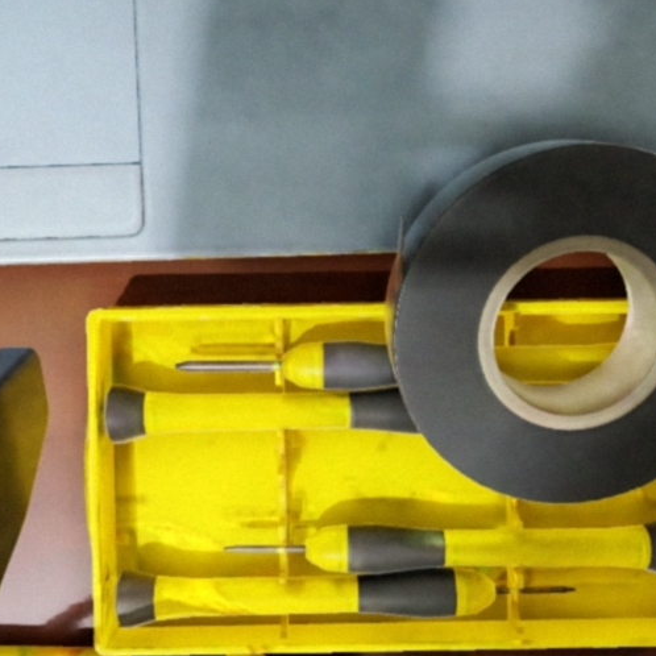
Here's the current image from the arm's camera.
The black electrical tape roll at column 607, row 431 and the spot at column 474, row 497: which of them is farther from the lens?
the spot at column 474, row 497
what depth is the spot at column 9, row 190 at
Report lengths in cm. Round it. Spell it out.
nineteen centimetres
From where the camera sits, does the spot at column 477, row 466 lie nearer than the spot at column 561, row 517?
yes
